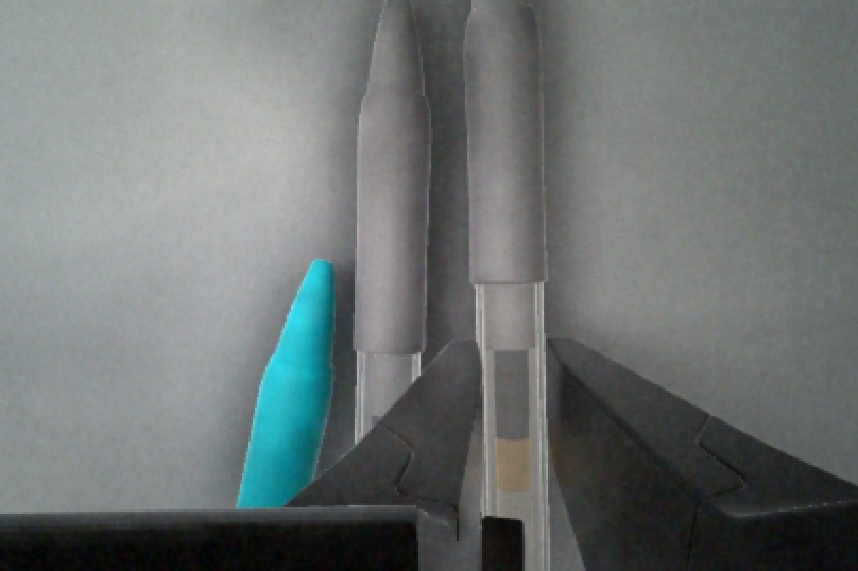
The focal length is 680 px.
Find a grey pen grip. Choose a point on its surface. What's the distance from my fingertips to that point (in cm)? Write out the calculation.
Where the fingertips would meet: pixel (506, 370), depth ≈ 10.9 cm
Grey pen grip: pixel (508, 217), depth ≈ 9.9 cm
Forward = object depth - fingertip depth = 9.9 - 10.9 = -1.0 cm
Right of the fingertips ≈ -0.1 cm
Down from the fingertips ≈ -2.3 cm
Straight-line distance = sqrt(forward^2 + right^2 + down^2) = sqrt((-1.0)^2 + (-0.1)^2 + (-2.3)^2) = 2.5 cm
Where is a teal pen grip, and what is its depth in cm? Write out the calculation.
Pixel: (279, 480)
Edge pixels: (261, 380), (332, 394)
Size in the image = sqrt((332 - 261)^2 + (394 - 380)^2) = 72 px
Physical size ≈ 1.1 cm
Distance from the camera = focal length * physical size / size in the image = 680 * 1.1 / 72 = 10.4 cm
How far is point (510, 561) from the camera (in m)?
0.099
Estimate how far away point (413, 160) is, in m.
0.105
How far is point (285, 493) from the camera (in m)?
0.107
